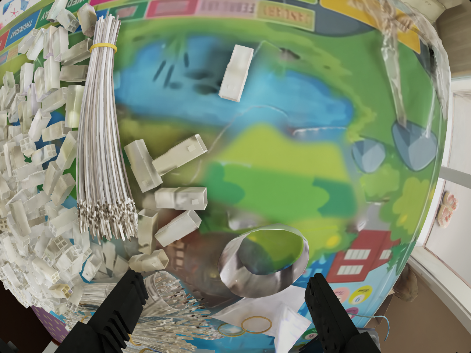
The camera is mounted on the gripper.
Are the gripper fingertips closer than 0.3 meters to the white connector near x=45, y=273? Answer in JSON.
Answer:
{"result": true}
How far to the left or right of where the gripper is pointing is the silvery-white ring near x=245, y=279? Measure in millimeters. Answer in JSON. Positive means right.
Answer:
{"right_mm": 12}
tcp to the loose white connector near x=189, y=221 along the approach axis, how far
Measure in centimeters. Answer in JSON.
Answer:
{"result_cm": 2.7}
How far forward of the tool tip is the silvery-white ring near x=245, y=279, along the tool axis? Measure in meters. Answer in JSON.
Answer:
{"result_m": 0.028}
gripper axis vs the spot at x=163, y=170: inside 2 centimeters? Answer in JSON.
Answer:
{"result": false}
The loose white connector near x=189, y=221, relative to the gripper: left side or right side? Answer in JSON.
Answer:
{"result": "left"}
